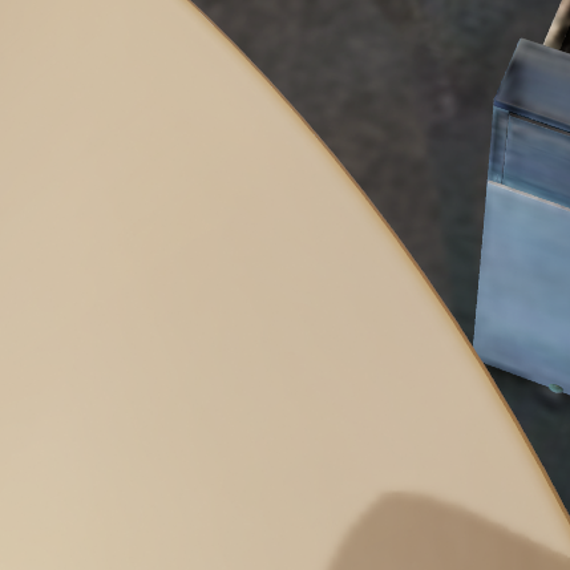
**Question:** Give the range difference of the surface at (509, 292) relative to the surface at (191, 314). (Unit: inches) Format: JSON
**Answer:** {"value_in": 37.0}

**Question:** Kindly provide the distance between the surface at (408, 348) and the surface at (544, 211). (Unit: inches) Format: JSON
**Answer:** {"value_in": 31.9}

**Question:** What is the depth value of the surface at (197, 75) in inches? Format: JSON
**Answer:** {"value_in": 14.3}

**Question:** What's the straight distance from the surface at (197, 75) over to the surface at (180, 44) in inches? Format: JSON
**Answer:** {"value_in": 0.4}

